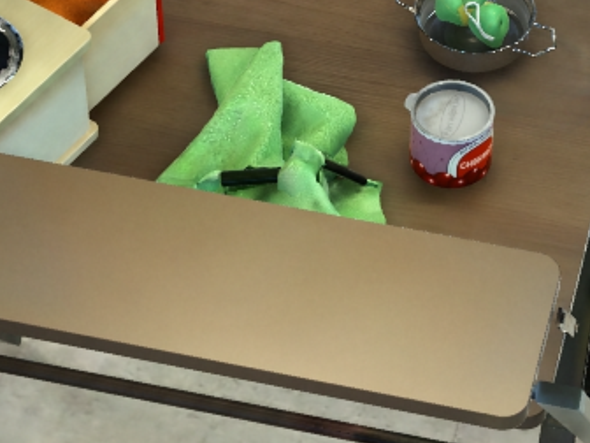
**Question:** Please report the distance between the lens and the surface at (568, 241).
Options: 2.11 m | 1.07 m
**Answer:** 2.11 m

**Question:** Pick the farther one: the green yellow plush toy @ (483, 18) or the surface at (494, 410).
Options: the surface at (494, 410) | the green yellow plush toy @ (483, 18)
**Answer:** the green yellow plush toy @ (483, 18)

**Question:** Find the depth of the purple container @ (455, 167).
Options: 2.13 m | 3.97 m
**Answer:** 2.13 m

**Question:** Compare the depth of the surface at (41, 352) and the surface at (315, 87); which is closer to the camera?
Options: the surface at (315, 87) | the surface at (41, 352)
**Answer:** the surface at (315, 87)

**Question:** what is distance of the surface at (450, 387) to the camera
Options: 1.86 m | 3.26 m
**Answer:** 1.86 m

**Question:** does the camera sit more than 3 m from the surface at (392, 403)
Options: Yes | No
**Answer:** No

**Question:** Compute the depth of the surface at (550, 210) in camera coordinates.
Options: 3.82 m | 1.19 m | 2.13 m
**Answer:** 2.13 m

**Question:** What distance is there between the purple container @ (455, 167) and the green yellow plush toy @ (483, 18)?
Options: 0.23 m | 0.10 m | 0.07 m | 0.15 m
**Answer:** 0.15 m

